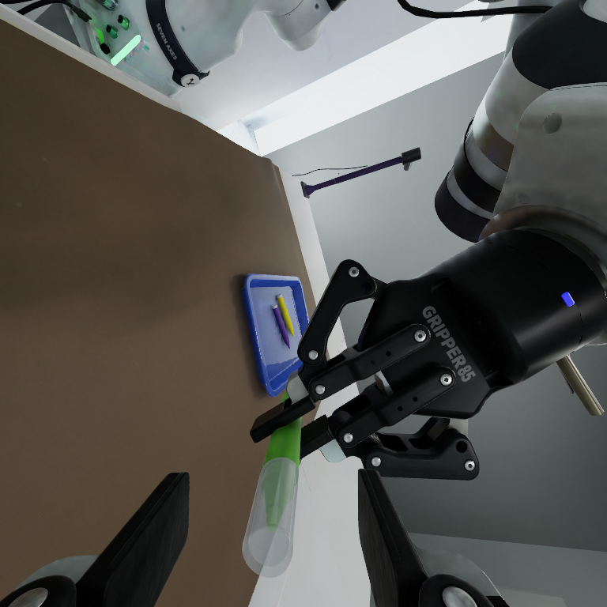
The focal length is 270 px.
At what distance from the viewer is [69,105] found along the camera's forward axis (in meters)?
0.31

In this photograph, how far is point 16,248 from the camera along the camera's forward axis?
0.24m

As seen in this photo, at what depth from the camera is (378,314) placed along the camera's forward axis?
14.4cm

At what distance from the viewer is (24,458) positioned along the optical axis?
8.72 inches

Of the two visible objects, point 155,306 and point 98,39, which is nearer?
point 155,306

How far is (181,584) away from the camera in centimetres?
32.5

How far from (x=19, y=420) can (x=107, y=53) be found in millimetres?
617

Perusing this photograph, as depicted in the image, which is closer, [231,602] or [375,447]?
[375,447]

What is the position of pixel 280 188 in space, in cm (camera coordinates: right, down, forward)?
(-8.0, -39.2, 91.5)

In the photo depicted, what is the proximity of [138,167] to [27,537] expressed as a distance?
41.9 centimetres

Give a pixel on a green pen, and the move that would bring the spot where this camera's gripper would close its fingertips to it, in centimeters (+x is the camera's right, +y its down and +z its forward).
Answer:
(280, 439), offset (-0.2, 0.0, 3.6)

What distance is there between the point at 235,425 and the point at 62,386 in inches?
10.94

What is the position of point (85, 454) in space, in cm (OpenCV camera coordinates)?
(-21.2, 14.7, 26.1)

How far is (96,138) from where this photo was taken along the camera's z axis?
0.33 meters

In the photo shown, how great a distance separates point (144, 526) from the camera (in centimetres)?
6.2

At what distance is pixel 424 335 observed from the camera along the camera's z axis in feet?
0.44

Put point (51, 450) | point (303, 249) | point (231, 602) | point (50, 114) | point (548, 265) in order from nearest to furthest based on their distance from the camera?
point (548, 265), point (51, 450), point (50, 114), point (231, 602), point (303, 249)

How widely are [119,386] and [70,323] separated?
0.08 meters
